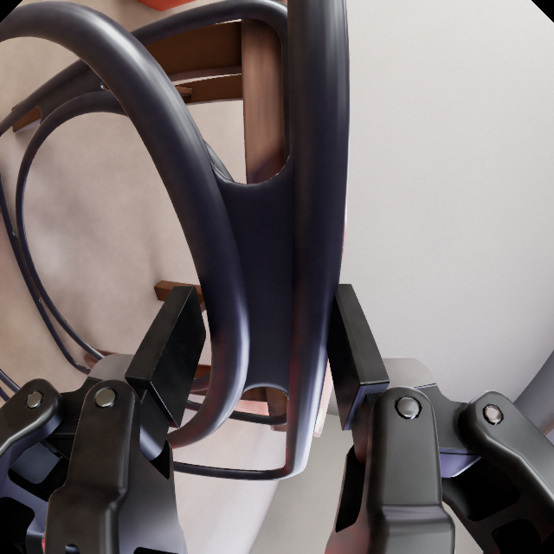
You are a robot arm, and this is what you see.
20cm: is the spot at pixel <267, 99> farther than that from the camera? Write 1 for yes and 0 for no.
0
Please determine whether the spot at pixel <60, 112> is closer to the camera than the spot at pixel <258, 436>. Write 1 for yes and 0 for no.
1
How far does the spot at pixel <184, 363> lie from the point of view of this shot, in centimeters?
6.5
